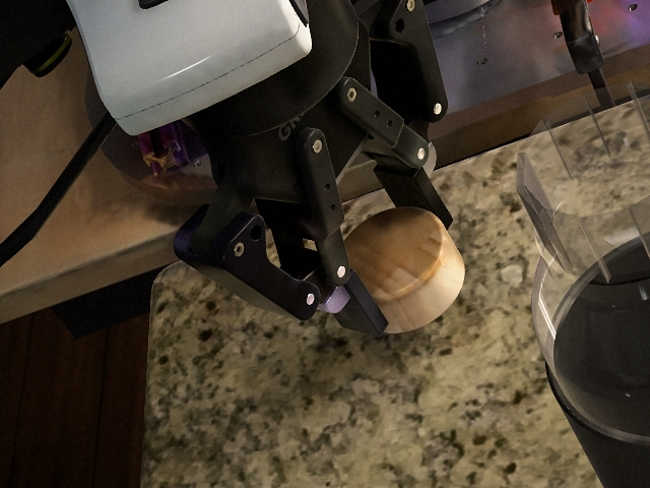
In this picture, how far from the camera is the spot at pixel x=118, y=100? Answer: I'd say 46.9 centimetres.
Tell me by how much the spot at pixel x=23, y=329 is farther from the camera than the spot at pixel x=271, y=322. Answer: by 159.4 centimetres
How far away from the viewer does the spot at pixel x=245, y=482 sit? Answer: Depth: 65.0 centimetres.
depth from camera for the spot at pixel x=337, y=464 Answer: Somewhere near 63.6 centimetres.
